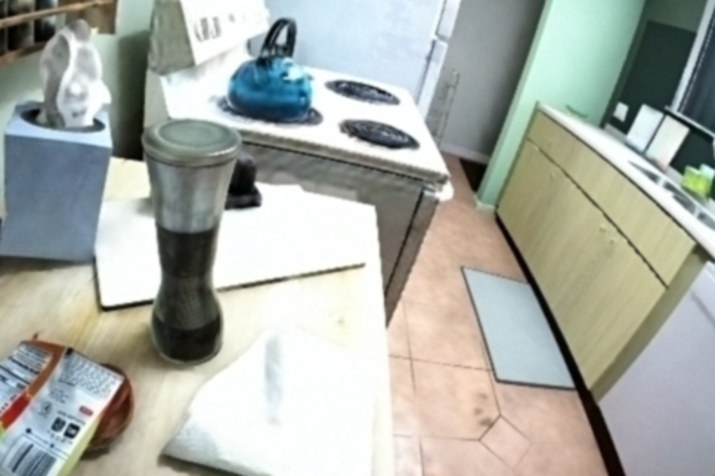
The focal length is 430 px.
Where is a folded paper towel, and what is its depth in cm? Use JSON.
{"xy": [319, 445], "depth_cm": 29.4}
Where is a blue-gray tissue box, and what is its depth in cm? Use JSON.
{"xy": [40, 207], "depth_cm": 34.6}
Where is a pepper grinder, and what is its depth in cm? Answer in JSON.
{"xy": [191, 334], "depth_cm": 32.0}
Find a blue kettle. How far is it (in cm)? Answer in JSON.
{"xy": [260, 83], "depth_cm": 77.3}
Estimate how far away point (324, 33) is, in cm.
138.6
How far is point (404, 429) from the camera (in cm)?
139.7
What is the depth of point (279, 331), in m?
0.382
